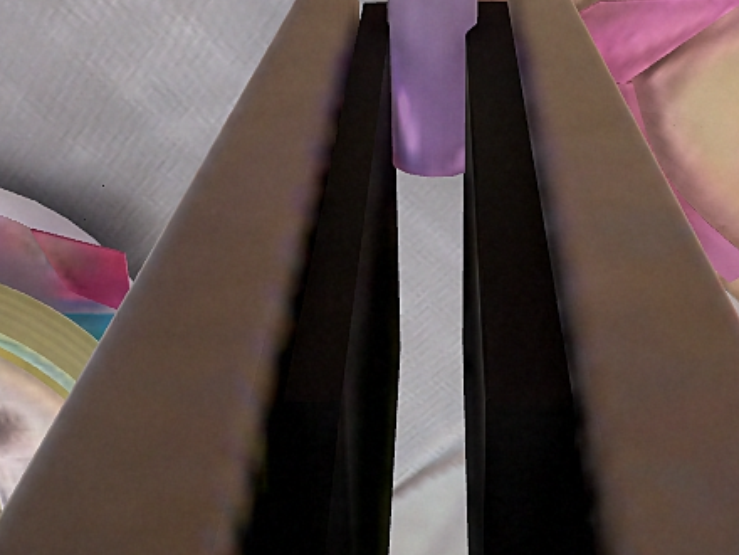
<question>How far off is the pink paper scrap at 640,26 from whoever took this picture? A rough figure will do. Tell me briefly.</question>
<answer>Approximately 14 cm.</answer>
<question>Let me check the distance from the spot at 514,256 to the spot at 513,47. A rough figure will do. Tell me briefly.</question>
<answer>Best guess: 3 cm.</answer>
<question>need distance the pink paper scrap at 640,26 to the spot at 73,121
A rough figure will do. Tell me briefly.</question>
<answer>Around 7 cm.</answer>
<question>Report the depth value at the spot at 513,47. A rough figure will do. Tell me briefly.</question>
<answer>Close to 8 cm.</answer>
